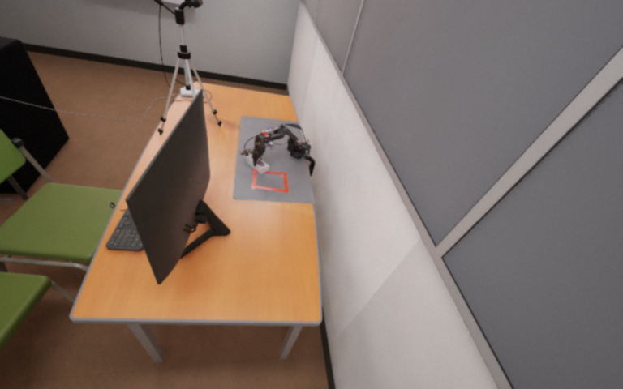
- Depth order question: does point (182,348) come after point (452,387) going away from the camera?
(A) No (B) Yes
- (B) Yes
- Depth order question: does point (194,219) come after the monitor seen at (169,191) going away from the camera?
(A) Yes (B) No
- (A) Yes
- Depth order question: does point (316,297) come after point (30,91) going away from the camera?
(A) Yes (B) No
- (B) No
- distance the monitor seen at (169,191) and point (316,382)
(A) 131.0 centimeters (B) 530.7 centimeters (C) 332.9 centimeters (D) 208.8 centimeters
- (A) 131.0 centimeters
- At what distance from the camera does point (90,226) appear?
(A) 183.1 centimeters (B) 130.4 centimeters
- (B) 130.4 centimeters
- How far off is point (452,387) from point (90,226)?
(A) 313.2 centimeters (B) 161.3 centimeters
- (B) 161.3 centimeters
